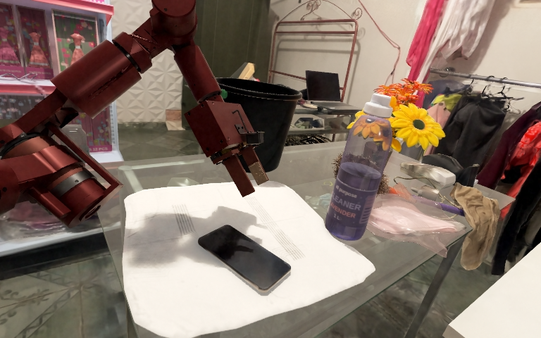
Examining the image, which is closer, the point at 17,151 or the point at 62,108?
the point at 17,151

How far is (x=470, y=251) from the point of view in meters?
0.683

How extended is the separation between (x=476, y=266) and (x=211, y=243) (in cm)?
64.8

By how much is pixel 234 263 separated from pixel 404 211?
1.352 feet

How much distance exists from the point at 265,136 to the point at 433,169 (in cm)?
55.7

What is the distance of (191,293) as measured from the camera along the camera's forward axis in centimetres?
37.3

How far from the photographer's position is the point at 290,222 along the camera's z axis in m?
0.568

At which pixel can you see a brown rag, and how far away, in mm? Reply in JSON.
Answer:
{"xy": [482, 223], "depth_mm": 689}

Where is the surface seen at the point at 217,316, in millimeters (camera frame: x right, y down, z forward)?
(-65, 181, 348)

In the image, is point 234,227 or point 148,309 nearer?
point 148,309

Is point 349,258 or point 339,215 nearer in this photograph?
point 349,258

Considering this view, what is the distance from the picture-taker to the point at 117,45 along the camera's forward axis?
0.421 metres

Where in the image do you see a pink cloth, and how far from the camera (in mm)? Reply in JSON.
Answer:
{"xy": [414, 216], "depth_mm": 605}

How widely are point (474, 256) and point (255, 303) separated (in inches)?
23.64

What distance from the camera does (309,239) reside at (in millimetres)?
523

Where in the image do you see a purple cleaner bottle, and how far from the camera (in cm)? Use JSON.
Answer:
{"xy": [346, 203], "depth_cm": 51.2}

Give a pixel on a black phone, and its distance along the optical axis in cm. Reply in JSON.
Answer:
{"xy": [231, 246], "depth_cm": 45.7}

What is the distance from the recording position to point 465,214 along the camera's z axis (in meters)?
0.693

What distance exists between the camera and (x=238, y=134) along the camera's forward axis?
46.4cm

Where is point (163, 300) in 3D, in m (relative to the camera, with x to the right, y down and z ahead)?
(-0.135, 0.166, 0.357)

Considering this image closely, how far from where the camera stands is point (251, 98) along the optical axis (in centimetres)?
65.8
